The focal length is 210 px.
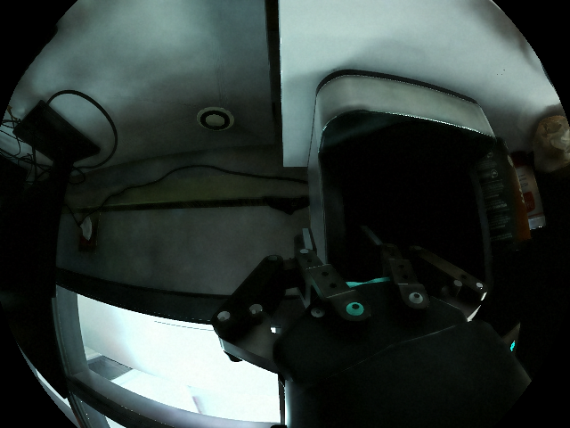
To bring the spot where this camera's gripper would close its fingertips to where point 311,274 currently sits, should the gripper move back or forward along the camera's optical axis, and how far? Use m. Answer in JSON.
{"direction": "back", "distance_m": 0.075}

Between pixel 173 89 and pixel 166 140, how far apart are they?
17.1cm

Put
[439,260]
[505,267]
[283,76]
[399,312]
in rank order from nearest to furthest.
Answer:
1. [399,312]
2. [439,260]
3. [283,76]
4. [505,267]

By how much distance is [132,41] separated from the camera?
155 mm

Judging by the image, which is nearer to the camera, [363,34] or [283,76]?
[363,34]

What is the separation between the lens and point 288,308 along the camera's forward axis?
397mm

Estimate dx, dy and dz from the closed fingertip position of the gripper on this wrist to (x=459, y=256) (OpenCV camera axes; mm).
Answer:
(176, 34, 22)

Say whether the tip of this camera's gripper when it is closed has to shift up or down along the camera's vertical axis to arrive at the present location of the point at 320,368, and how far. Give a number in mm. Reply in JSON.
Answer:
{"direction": "down", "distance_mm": 28}

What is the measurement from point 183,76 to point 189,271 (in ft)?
1.324

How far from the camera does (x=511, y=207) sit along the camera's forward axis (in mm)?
147

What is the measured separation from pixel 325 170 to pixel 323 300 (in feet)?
0.399

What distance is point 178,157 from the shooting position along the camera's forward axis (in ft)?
1.663

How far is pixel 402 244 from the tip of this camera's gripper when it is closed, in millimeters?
149

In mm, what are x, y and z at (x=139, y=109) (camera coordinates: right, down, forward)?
(-285, -205, 293)

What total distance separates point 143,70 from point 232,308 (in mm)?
360

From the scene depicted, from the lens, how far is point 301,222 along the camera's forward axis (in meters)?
0.459

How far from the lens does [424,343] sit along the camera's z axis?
0.029 meters

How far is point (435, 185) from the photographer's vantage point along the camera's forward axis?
227 millimetres

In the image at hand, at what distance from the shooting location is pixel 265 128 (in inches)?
16.15

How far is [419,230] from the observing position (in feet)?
0.787

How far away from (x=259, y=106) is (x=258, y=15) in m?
0.182

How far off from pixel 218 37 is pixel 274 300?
307mm

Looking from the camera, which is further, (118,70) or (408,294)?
(118,70)

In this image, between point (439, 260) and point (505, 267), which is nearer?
point (439, 260)

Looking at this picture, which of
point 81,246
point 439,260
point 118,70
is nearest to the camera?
point 439,260

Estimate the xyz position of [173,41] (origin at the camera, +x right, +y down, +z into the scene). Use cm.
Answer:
(-15.3, -23.6, 18.1)

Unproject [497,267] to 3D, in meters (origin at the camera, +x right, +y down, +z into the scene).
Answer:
(0.504, 0.128, 0.286)
